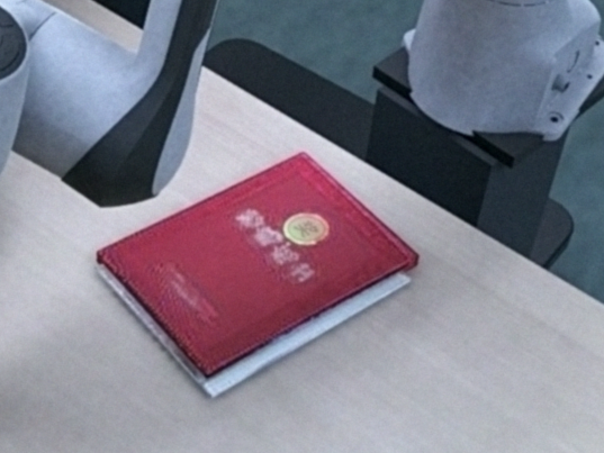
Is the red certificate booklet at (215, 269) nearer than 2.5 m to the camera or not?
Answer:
Yep
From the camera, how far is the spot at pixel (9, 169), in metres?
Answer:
1.29
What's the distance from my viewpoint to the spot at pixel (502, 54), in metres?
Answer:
1.32
